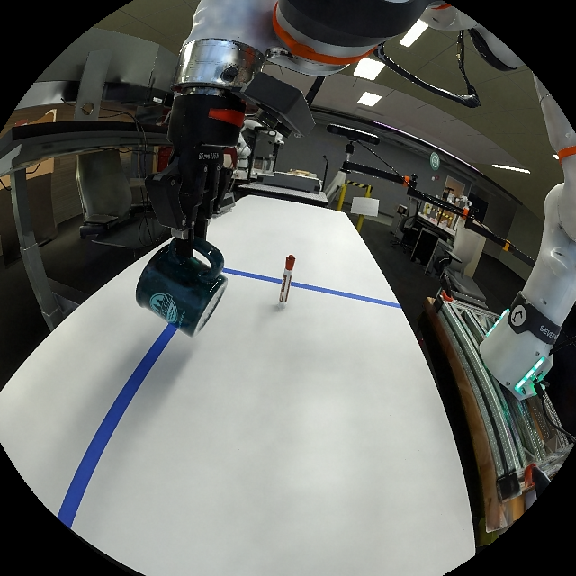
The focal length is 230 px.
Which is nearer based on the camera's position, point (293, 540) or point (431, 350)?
point (293, 540)

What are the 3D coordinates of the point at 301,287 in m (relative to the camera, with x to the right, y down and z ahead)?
(0.035, -0.001, 0.568)

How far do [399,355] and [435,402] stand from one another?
12.7cm

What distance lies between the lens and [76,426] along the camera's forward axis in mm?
163

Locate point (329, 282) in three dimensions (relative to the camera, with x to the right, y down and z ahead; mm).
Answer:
(116, -16, 619)

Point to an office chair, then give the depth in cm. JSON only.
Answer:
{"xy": [108, 203], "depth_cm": 109.8}

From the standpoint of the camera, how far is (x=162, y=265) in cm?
24.0

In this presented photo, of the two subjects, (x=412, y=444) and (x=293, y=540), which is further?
(x=412, y=444)

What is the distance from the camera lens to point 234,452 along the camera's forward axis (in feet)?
0.703

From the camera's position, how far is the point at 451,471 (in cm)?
19.0

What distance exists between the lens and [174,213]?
0.175 meters

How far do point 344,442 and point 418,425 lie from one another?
0.135m

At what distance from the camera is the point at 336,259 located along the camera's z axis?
2.528 ft

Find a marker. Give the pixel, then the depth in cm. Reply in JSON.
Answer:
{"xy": [287, 274], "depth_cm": 43.5}

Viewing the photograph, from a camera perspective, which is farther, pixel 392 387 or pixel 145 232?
pixel 145 232

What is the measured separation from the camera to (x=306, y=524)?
14.6 centimetres

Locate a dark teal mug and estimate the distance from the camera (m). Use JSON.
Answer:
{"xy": [192, 289], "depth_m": 0.244}

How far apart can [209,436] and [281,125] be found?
1.180ft

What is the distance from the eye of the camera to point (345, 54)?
0.362 feet

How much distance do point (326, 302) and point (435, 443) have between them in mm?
381
